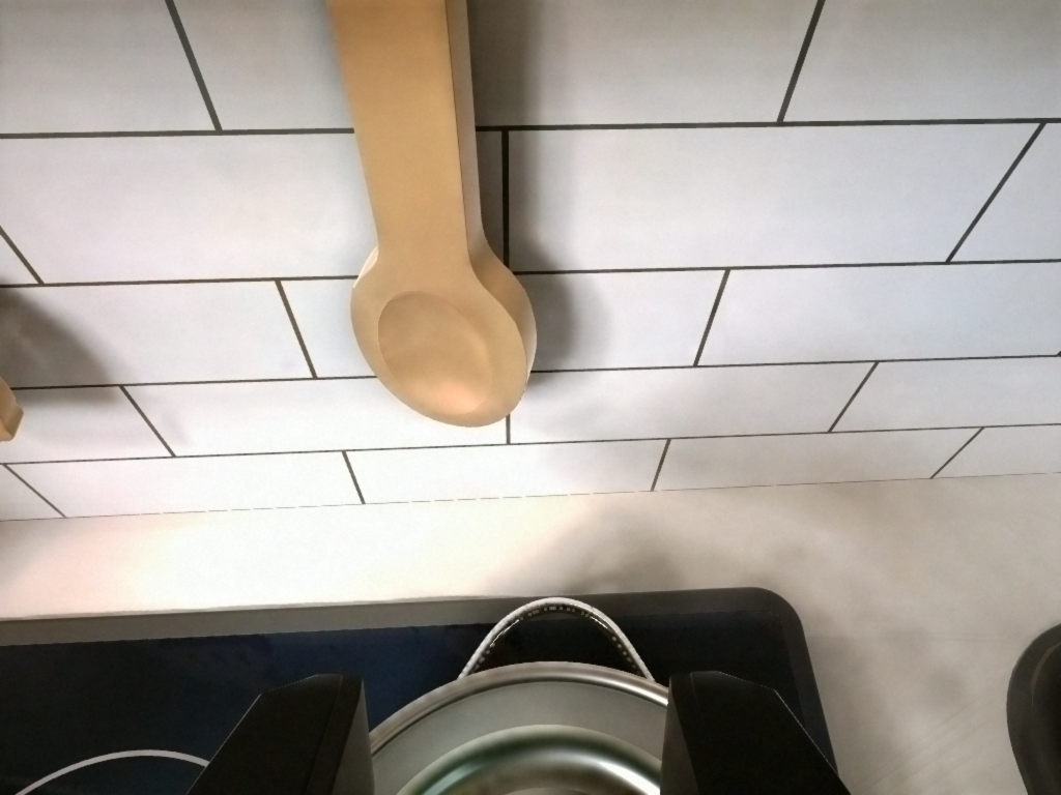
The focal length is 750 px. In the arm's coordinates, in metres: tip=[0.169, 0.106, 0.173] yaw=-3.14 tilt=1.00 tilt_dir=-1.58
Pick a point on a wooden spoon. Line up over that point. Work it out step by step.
Wooden spoon: at (433, 320)
Spot straight below the gripper: below the picture
Error right in the picture ≈ -0.017 m
Error up in the picture ≈ 0.074 m
Picture right, in the arm's axes = (cos(yaw), sin(yaw)) = (cos(-3.14), sin(-3.14)) = (-1.000, -0.002)
Picture up, in the arm's axes = (-sin(yaw), cos(yaw)) = (0.002, -1.000)
Move = error right × picture right + error up × picture up = -0.017 × (-1.000, -0.002) + 0.074 × (0.002, -1.000) = (0.017, -0.074) m
Goal = tip + move = (0.169, 0.106) + (0.017, -0.074) = (0.186, 0.032) m
Distance to move = √(0.017² + (-0.074)²) = 0.076 m
Lined up before the move (within 0.02 m)? 0.076 ≥ 0.02, so no
